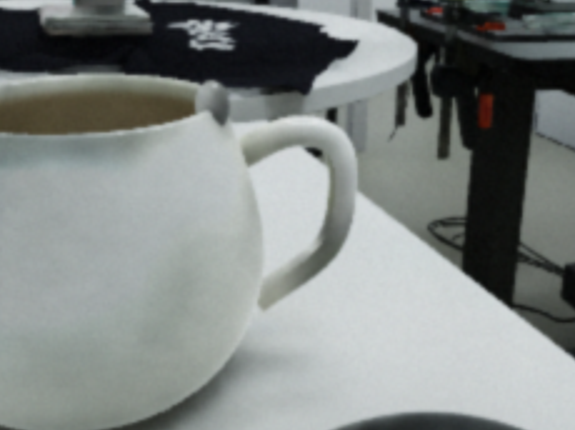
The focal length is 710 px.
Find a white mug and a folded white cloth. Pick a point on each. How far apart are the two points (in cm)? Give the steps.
White mug: at (83, 186), depth ~ 19.4 cm
Folded white cloth: at (103, 18), depth ~ 91.8 cm
Offset in the image plane ~ 33.2 cm
Depth offset = 91.8 - 19.4 = 72.4 cm
Total distance = sqrt(offset in the image plane**2 + depth offset**2) = sqrt(33.2**2 + 72.4**2) = 79.6 cm
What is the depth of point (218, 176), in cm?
22.3
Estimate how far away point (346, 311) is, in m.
0.31
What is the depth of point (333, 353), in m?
0.28
